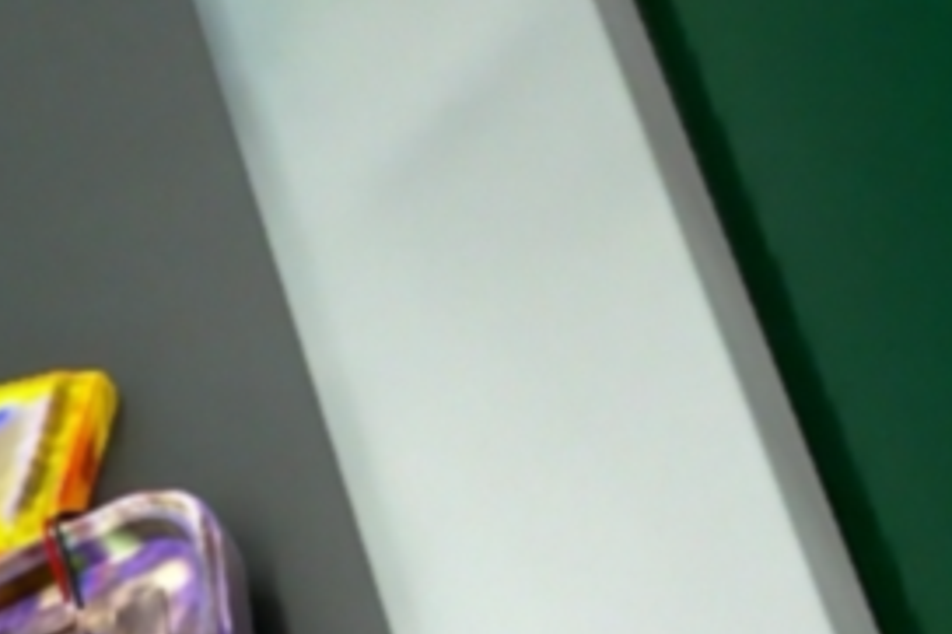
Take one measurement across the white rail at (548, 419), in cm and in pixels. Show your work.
True span ≈ 4.4 cm
Endpoints: (350, 496), (762, 337)
Apparent span = √((762 − 350)² + (496 − 337)²) = 442 px
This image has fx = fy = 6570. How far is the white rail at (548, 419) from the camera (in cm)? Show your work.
Depth = focal length × true span / apparent span = 6570 × 4.4 / 442 = 65.4 cm
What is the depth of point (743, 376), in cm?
63.3
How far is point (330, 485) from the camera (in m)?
0.650
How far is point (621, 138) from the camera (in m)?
0.663
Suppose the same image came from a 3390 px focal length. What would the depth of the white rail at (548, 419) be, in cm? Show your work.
Depth = focal length × true span / apparent span = 3390 × 4.4 / 442 = 33.7 cm
